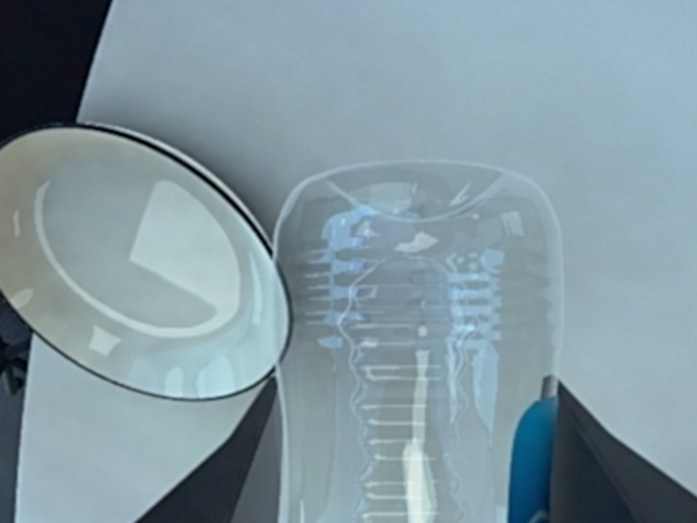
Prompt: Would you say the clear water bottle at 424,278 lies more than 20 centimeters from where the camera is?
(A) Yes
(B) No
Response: (B)

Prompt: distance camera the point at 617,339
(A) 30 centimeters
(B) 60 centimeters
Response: (A)

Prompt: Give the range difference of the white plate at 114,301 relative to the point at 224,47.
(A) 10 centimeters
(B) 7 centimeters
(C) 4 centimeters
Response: (A)

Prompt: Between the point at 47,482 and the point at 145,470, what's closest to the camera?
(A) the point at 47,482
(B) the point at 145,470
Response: (B)

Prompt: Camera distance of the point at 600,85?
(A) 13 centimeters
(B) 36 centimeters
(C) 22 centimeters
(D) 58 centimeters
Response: (C)

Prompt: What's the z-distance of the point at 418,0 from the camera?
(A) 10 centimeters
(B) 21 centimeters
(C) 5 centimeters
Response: (B)

